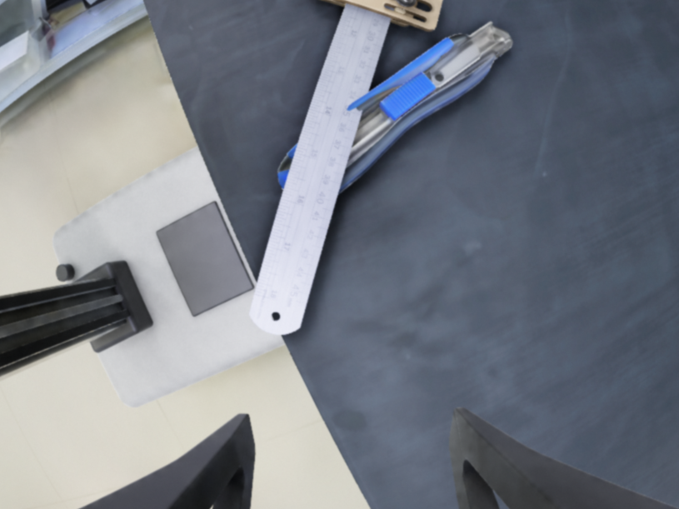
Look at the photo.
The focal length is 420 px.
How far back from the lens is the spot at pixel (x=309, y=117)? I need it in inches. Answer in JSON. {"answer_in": 8}
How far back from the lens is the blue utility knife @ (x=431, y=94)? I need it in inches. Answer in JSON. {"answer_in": 9}
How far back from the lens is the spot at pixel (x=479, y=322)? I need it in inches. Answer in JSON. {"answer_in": 9}
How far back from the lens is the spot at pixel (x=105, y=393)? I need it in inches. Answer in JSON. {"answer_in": 41}
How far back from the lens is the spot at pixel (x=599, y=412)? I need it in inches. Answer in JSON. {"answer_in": 10}
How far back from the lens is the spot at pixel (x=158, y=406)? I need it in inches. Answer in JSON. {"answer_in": 41}
